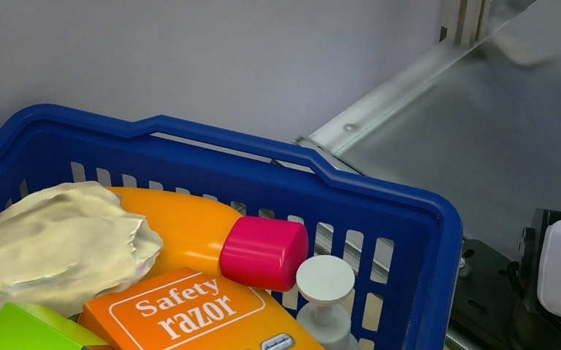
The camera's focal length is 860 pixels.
How far does the camera sit from pixel x=238, y=22?

That's 676 mm.

Please report the distance between the lens and the blue plastic basket at x=146, y=157.

Roughly 527 mm.

Q: distance between pixel x=238, y=22 and pixel x=226, y=26?

13 mm or so.

Estimate how far from the lens pixel x=226, y=26 is.

It's about 668 mm away.

distance from camera to pixel x=105, y=68?

Its depth is about 595 mm.

Find the distance between pixel x=158, y=272 and the camera.

Looks like 492 mm.

